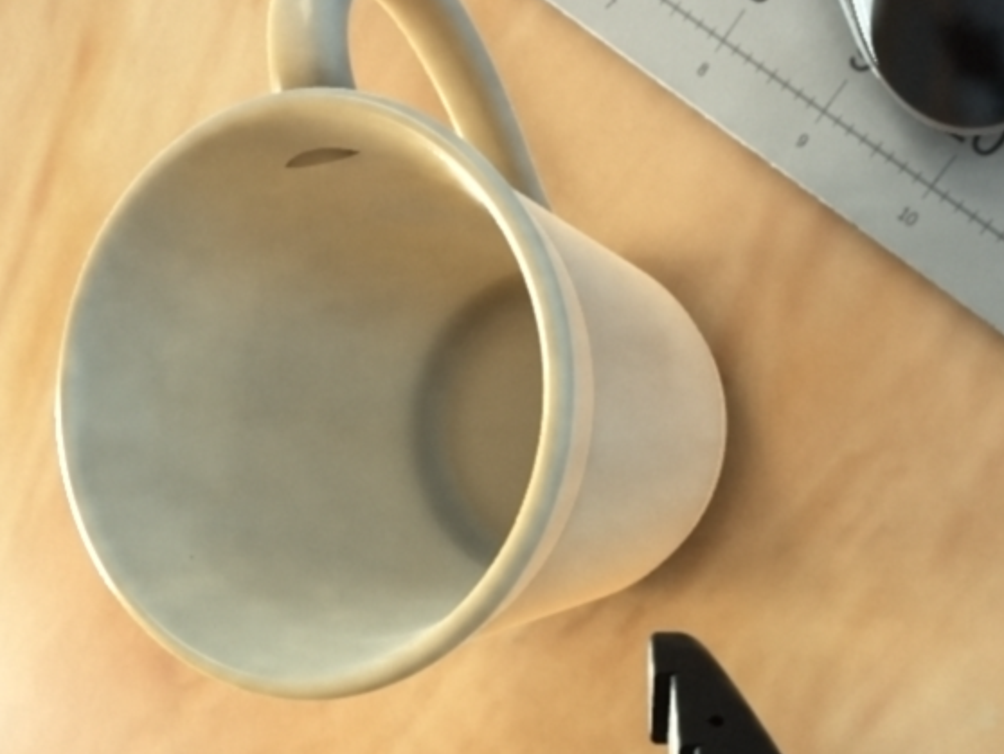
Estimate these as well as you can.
| depth to the mug | 24.0 cm |
| the mug width across | 8.0 cm |
